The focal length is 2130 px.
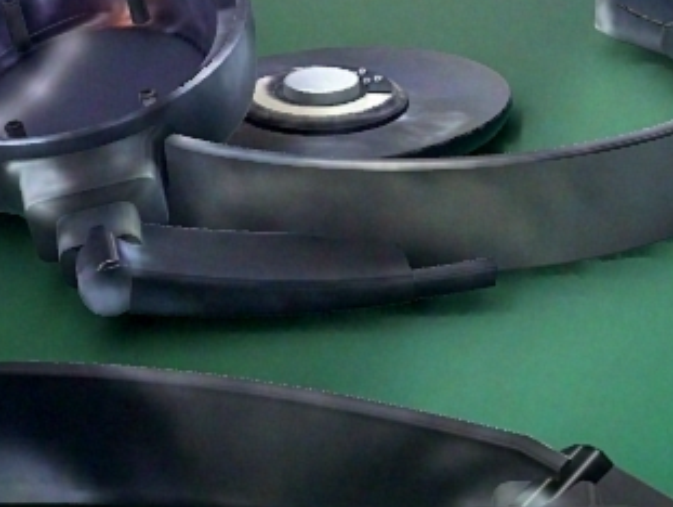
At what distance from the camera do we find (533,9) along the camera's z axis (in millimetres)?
609

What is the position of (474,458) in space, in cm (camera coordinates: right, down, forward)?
(2.2, 3.2, 33.4)

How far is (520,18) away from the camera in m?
0.60

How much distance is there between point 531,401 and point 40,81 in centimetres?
18.1

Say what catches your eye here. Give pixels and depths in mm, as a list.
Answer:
- black headphones [109,55]: 528 mm

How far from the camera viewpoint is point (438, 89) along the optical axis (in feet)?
1.73

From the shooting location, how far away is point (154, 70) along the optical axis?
0.52m

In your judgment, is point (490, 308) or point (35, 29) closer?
point (490, 308)

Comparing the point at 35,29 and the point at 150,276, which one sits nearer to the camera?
the point at 150,276

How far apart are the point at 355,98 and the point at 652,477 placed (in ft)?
0.56

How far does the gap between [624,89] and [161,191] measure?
0.16 m

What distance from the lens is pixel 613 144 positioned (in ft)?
1.45

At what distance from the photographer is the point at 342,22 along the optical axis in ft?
1.97

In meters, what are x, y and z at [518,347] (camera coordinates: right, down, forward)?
(0.036, 0.018, 0.417)

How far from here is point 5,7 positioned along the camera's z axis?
520mm

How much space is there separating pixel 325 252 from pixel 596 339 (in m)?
0.06

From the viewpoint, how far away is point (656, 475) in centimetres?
37.1
